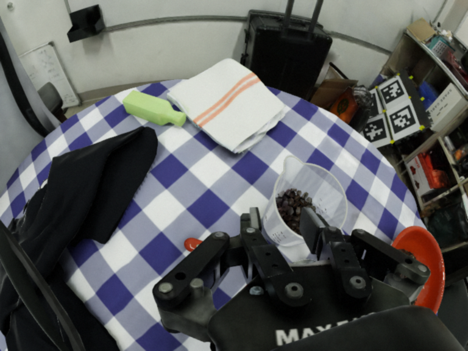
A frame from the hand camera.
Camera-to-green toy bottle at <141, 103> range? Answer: 12.0 inches
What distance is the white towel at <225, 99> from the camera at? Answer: 13.0 inches
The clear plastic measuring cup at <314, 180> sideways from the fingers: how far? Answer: 2.1 inches right
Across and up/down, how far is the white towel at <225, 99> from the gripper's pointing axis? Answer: 2.3 inches left and 4.5 inches up
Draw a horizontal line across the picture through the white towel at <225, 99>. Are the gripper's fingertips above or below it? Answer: below
